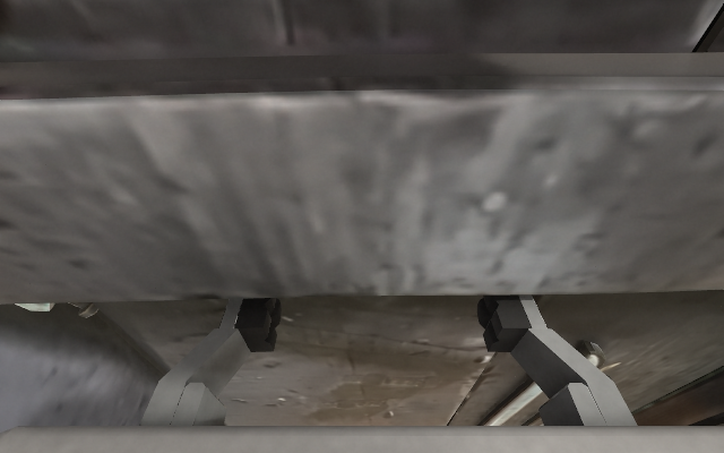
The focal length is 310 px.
What is the depth value of the surface at <509, 407>?
[1] 23.6 cm [2] 13.7 cm [3] 4.6 cm [4] 8.0 cm

1

Checking: how far is the surface at <277, 316> from the surface at <145, 71>?
[1] 8.7 cm [2] 3.0 cm [3] 5.1 cm [4] 1.8 cm

1

Would you say the surface at <147, 160> lies more than 20 cm from where the camera is?
[1] Yes [2] No

2

Depth estimate for the surface at <574, 355>, please.
[1] 9.4 cm [2] 2.8 cm [3] 17.5 cm [4] 5.1 cm

1

What's the distance to the surface at <145, 71> from the camera position?
[1] 1.9 cm [2] 6.4 cm [3] 3.5 cm [4] 11.7 cm

2

Depth estimate for the surface at <170, 228>, please.
[1] 15.1 cm [2] 8.1 cm

2

Find the distance between the surface at <277, 316> and the camera.
[1] 11.9 cm [2] 16.9 cm [3] 23.9 cm

1

